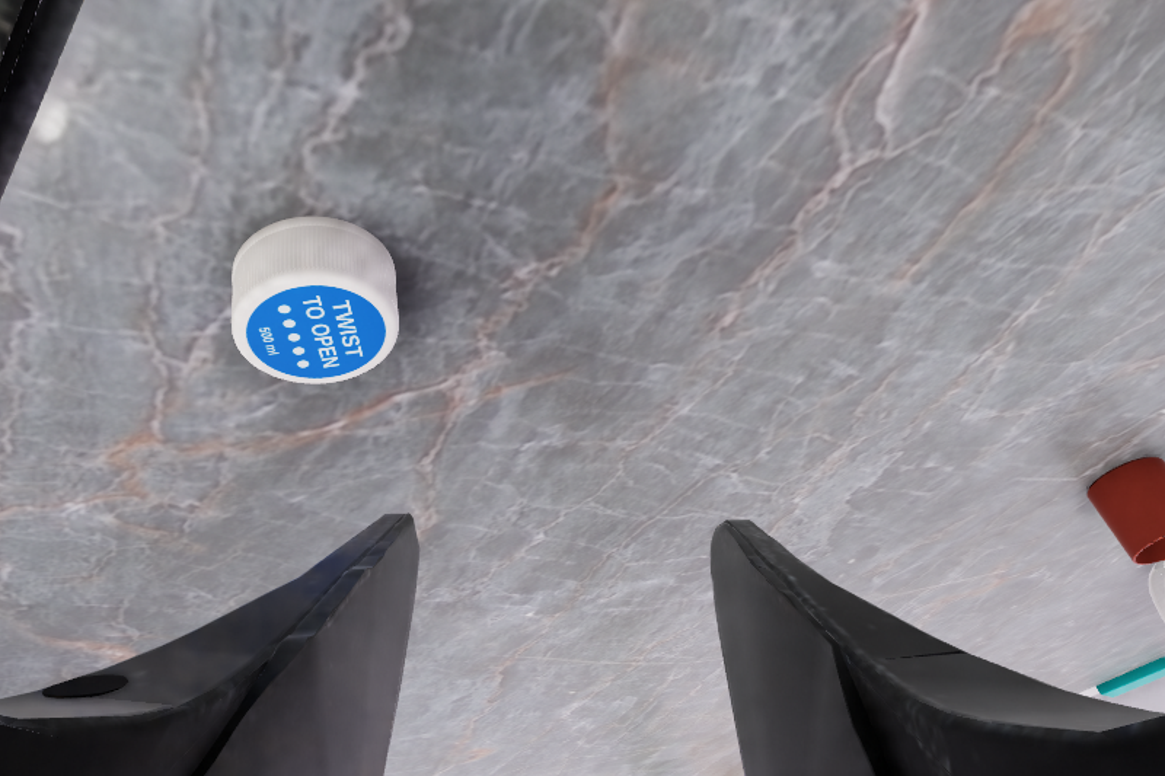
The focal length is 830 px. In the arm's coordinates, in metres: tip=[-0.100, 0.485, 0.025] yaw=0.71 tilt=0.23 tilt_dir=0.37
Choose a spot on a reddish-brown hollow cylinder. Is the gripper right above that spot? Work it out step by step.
Reddish-brown hollow cylinder: pixel (1148, 524)
Where the gripper would land: (512, 278)
Error right in the image ≈ 0.219 m
Error up in the image ≈ -0.146 m
Image right, in the arm's axes = (cos(yaw), sin(yaw)) = (cos(0.71), sin(0.71)) = (0.758, 0.652)
Image up, in the arm's axes = (-sin(yaw), cos(yaw)) = (-0.652, 0.758)
Move = error right · image right + error up · image up = 0.219 · (0.758, 0.652) + (-0.146) · (-0.652, 0.758) = (0.261, 0.032) m
Target = tip + move = (-0.100, 0.485) + (0.261, 0.032) = (0.161, 0.517) m
Distance to move = √(0.261² + 0.032²) = 0.263 m
Lined up (within 0.02 m)? 0.263 ≥ 0.02, so no
